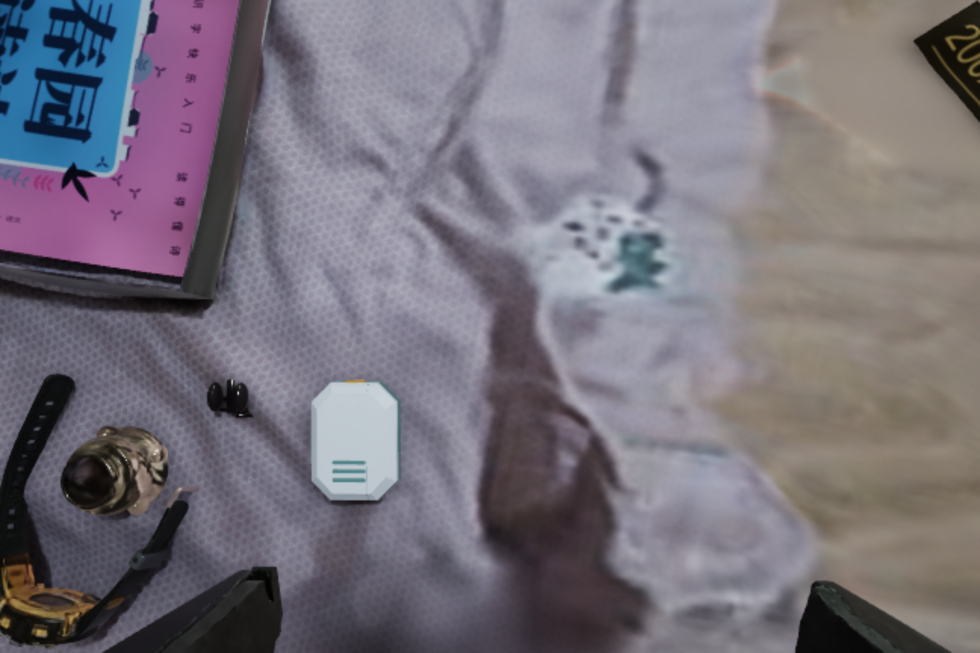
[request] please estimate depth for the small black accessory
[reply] 339 millimetres
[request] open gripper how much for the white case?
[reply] 45 millimetres
